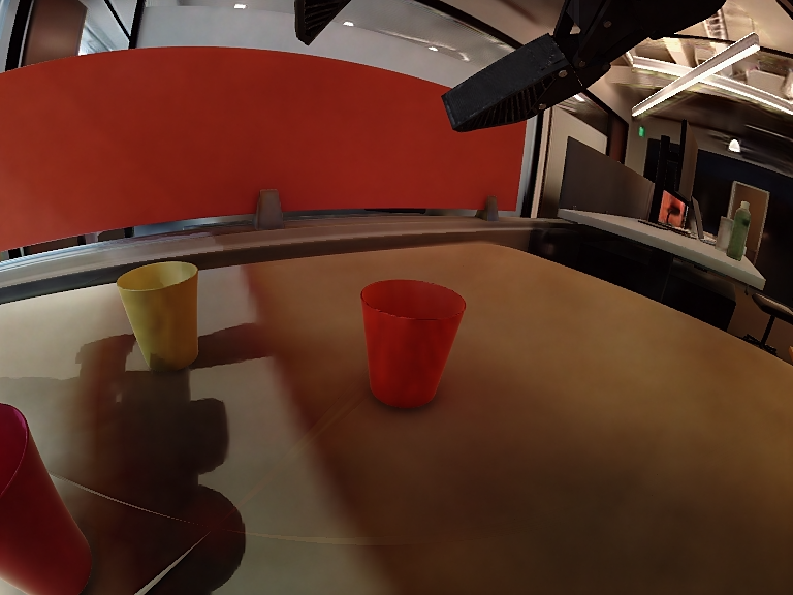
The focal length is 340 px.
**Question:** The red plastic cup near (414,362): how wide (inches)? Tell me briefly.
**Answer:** Close to 2.4 inches.

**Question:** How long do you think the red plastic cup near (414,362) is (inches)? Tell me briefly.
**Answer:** Maybe 4.0 inches.

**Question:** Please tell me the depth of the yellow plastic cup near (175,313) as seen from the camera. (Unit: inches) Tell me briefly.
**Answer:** Roughly 9.2 inches from the viewpoint.

